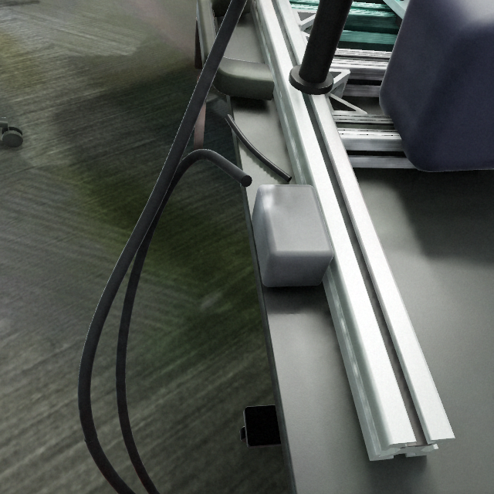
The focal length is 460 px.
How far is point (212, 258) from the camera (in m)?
1.319
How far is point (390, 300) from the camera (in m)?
0.297
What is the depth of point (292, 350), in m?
0.306
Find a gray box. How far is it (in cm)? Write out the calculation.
Position in the image: (306, 235)
Edge pixels: (283, 184), (300, 286)
Span in pixels = sqrt((300 - 283)^2 + (286 - 184)^2) = 103 px
True span: about 7.7 cm
Depth = focal length * true span / span in pixels = 460 * 7.7 / 103 = 34.4 cm
